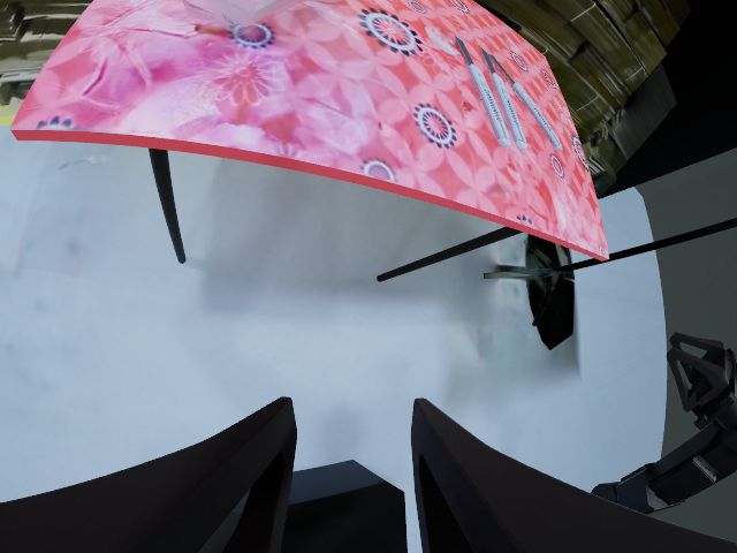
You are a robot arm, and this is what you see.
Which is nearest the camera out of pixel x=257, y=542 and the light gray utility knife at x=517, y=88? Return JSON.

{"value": "pixel x=257, y=542"}

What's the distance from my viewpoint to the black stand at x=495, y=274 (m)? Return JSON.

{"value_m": 1.404}

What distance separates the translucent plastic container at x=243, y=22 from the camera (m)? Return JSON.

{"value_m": 0.218}

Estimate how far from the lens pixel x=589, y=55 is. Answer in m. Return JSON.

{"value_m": 0.870}

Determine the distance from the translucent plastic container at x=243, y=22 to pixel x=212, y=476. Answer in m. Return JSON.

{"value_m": 0.335}

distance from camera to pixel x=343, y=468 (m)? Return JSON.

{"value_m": 0.879}

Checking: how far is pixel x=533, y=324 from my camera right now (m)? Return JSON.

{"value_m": 1.558}

